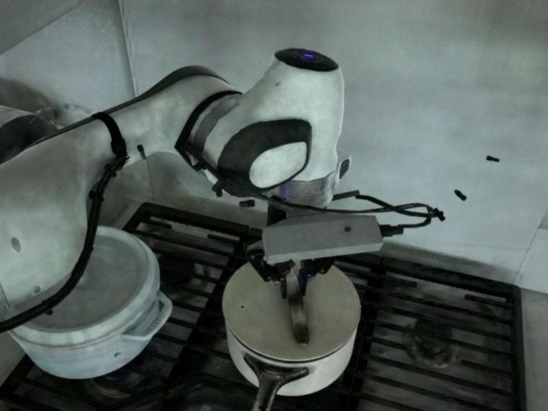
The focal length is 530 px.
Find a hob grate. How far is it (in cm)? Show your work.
Location: (361, 374)
Edges: (364, 333), (523, 333)
Apparent size = 523 - 364 = 159 px
True size ≈ 25.8 cm
Distance from the camera = focal length × true size / apparent size = 530 × 25.8 / 159 = 86.0 cm
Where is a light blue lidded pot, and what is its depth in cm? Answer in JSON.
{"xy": [137, 336], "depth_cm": 76.1}
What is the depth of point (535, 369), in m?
0.884
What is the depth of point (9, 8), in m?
0.686
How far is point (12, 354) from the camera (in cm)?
91.4
